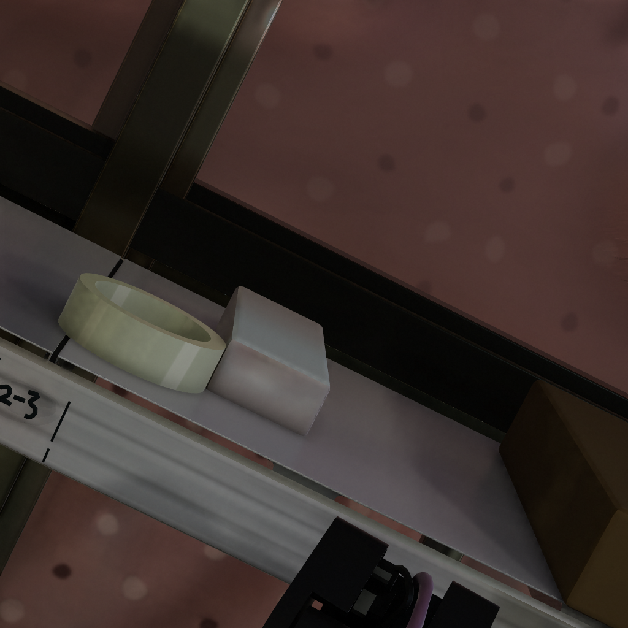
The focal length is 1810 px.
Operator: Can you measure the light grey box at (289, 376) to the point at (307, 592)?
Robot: 0.271 m.
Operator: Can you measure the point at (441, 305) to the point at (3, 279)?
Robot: 0.542 m.
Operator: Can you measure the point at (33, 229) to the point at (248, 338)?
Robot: 0.266 m.
